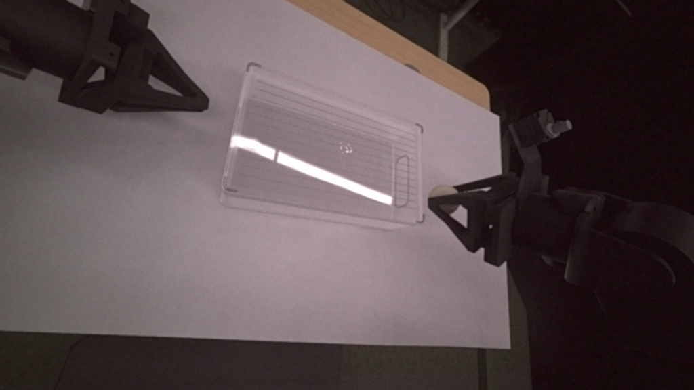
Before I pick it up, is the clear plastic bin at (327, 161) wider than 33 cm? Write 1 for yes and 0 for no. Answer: 0
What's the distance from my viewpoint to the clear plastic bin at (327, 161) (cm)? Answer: 30.7
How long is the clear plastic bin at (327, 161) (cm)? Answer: 25.3
